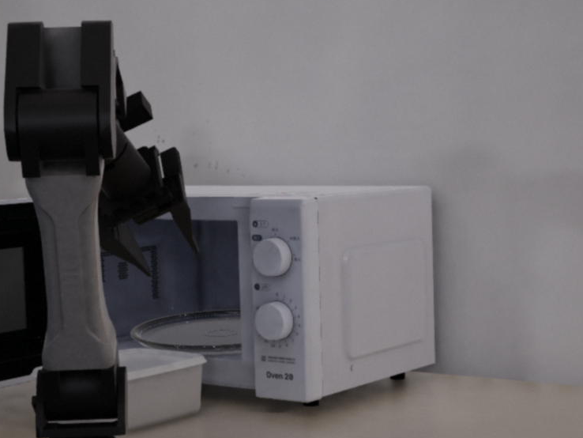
Question: From where the camera is, is the surface at column 61, row 383 the more distant one compared to the white plastic container lid seen at column 148, row 359?
Answer: No.

Question: From where the camera is, is the surface at column 337, row 426 the more distant one compared to the surface at column 188, row 158?
Answer: No.

Question: From where the camera is, is the surface at column 257, row 167 the more distant one compared to the surface at column 571, row 427?
Answer: Yes.

Question: I'd like the distance from the camera to the surface at column 310, row 101. (Unit: feet) Round it. Digits only.
Answer: 7

